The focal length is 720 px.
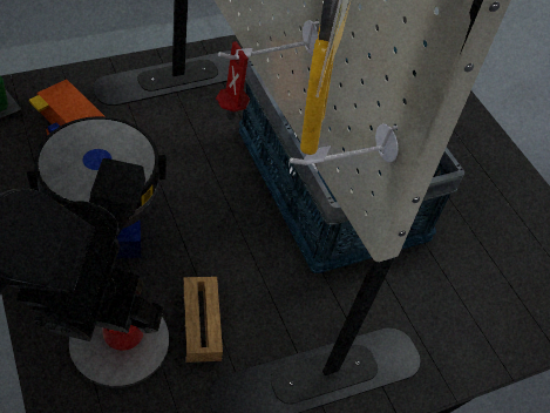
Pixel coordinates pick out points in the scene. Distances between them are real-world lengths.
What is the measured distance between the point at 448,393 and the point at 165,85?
660mm

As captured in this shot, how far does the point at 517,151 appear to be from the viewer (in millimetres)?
1208

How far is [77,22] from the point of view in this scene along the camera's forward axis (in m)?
2.341

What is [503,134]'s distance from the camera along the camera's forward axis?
1231 millimetres

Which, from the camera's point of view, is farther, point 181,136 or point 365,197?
point 181,136

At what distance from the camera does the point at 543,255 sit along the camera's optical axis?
1076 mm

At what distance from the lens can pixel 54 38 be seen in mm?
2280

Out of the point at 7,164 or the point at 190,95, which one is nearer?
the point at 7,164

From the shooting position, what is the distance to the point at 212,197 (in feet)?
3.498

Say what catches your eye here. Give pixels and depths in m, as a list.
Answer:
- yellow pliers (340, 0): 0.422 m

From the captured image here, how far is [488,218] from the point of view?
110.7cm

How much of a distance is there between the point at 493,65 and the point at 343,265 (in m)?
1.680

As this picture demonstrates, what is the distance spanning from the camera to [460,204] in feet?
3.669

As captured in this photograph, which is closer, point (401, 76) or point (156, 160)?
point (401, 76)

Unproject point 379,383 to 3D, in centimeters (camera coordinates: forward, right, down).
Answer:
(90.8, 13.1, 22.2)

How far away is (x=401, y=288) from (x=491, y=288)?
0.131 metres

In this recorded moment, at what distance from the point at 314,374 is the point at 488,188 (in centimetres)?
44.8

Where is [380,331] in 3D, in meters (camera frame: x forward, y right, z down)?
(0.955, 0.139, 0.165)
